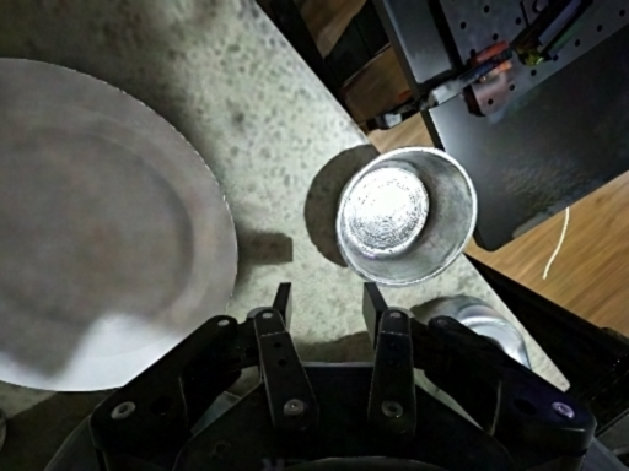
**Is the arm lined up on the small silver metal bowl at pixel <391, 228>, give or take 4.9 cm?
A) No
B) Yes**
A

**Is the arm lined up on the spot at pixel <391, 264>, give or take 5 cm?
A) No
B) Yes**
A

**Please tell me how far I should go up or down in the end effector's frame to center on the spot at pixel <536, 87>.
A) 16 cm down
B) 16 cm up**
B

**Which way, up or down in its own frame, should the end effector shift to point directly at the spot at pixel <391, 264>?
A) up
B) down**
B

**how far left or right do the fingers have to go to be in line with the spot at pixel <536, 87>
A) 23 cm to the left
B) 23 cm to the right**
B

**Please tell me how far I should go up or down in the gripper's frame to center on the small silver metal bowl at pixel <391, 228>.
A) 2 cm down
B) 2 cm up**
B

